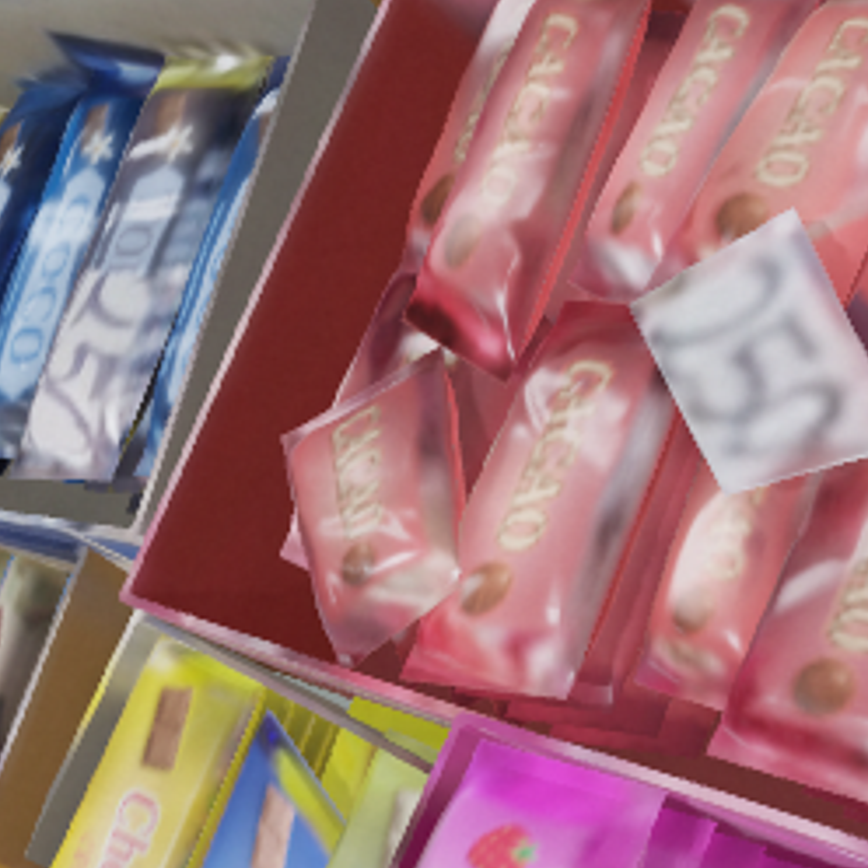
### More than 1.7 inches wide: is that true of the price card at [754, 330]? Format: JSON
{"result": false}

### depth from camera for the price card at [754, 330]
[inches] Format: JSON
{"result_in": 11.5}

